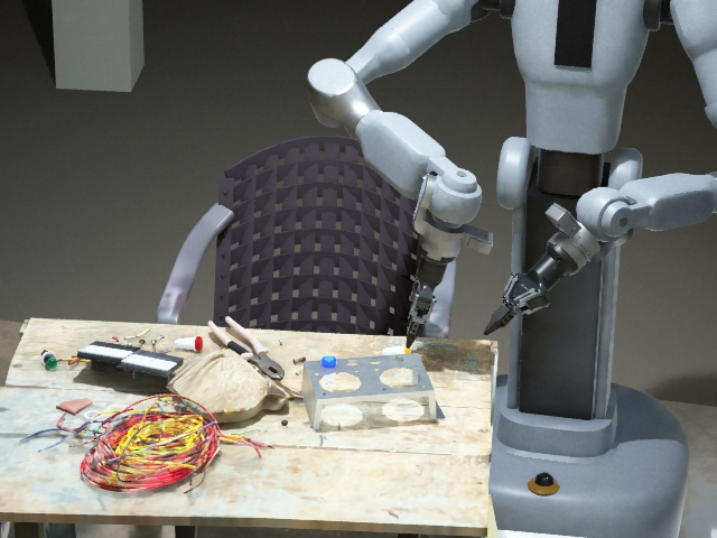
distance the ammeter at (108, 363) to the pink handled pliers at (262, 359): 0.28m
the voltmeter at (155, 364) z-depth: 3.66m
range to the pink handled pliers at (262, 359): 3.77m
